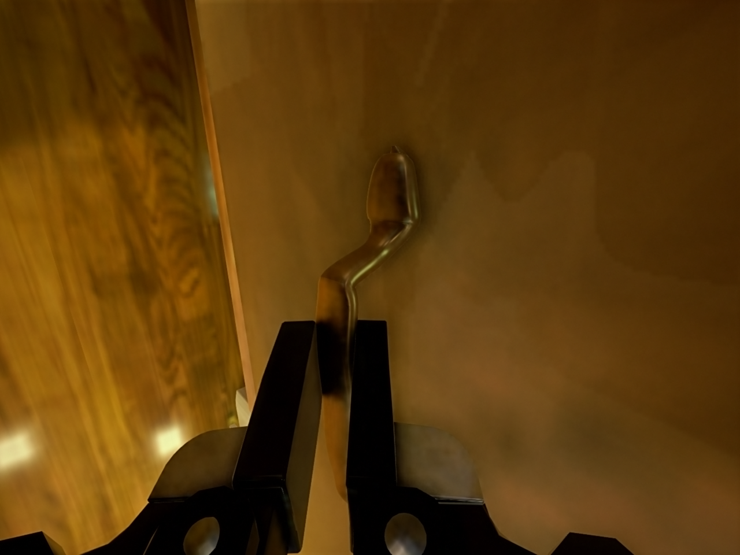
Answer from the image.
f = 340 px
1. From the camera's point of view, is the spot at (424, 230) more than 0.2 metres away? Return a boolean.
False
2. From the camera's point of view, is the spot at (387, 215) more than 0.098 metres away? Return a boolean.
False
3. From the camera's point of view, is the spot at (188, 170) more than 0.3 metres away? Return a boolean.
True
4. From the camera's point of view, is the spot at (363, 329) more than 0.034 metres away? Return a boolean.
True
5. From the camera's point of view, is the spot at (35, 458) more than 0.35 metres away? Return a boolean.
True
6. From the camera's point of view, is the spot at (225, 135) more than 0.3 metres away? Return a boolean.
False
